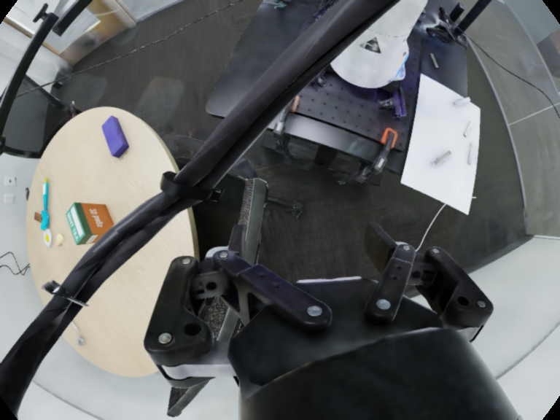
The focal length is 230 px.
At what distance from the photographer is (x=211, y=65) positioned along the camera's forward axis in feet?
4.104

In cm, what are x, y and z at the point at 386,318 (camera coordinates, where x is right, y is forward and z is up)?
(3.7, 6.7, -3.7)

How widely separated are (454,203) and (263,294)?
1.726 feet

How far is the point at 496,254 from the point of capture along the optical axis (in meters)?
1.066

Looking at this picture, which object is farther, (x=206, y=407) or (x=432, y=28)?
(x=206, y=407)

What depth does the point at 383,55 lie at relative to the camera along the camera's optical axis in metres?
0.296

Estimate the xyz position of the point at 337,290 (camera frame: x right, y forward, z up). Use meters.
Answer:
(0.024, 0.090, -0.033)

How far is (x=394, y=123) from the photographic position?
427mm

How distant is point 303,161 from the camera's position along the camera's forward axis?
3.953 ft

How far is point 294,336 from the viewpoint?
68 mm

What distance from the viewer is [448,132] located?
0.422m

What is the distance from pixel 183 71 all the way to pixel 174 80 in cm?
8.7

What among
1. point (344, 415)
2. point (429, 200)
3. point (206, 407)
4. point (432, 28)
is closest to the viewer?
point (344, 415)

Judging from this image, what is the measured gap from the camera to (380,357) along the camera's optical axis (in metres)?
0.034

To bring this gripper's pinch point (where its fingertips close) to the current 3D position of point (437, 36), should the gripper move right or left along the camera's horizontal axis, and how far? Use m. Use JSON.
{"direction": "right", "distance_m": 0.434}

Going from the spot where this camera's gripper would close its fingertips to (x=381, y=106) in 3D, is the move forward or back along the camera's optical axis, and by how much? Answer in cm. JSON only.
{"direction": "forward", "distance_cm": 25.6}

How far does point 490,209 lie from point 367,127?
56.34 inches

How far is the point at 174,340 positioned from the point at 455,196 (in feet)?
1.853

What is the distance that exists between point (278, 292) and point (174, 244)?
491 millimetres

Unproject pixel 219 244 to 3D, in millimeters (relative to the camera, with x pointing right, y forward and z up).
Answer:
(-206, 768, -118)

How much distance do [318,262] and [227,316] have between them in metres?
0.963

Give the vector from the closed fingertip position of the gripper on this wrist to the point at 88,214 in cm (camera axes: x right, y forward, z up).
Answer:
(-49.3, 26.5, 0.1)

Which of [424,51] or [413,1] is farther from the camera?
[424,51]

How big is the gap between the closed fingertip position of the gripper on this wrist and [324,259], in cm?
107.3

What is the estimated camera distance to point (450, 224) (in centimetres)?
113.9

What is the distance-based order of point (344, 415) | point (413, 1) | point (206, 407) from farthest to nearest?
point (206, 407) → point (413, 1) → point (344, 415)

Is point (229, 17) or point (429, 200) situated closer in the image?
point (429, 200)
